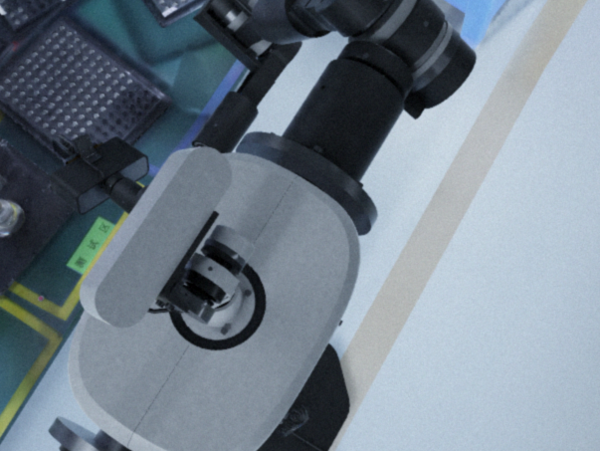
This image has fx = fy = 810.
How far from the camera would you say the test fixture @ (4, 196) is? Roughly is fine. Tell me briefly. Maybe 142 centimetres.
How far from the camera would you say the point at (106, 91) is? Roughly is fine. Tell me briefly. Maybe 150 centimetres.
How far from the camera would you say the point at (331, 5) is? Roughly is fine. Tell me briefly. Maybe 90 centimetres.
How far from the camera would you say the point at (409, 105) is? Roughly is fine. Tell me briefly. Maybe 97 centimetres.
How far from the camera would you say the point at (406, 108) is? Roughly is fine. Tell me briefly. Maybe 97 centimetres.
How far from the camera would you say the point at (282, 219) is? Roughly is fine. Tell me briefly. Maybe 78 centimetres.
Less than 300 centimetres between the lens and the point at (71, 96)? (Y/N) Y
